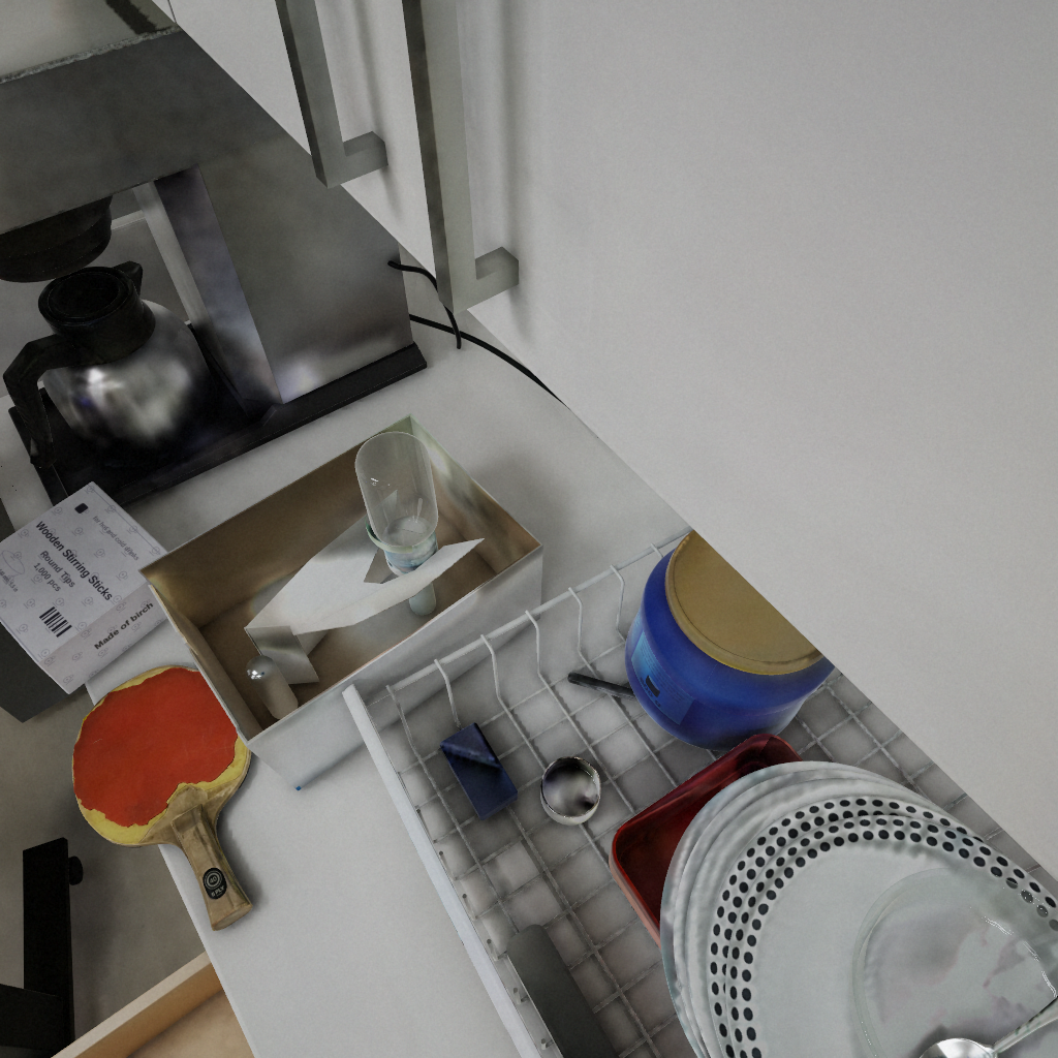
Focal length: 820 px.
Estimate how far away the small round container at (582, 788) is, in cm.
67.7
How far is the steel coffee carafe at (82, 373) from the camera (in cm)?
80.7
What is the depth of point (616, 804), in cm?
72.5
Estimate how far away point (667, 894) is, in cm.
61.0
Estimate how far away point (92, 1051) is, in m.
0.69
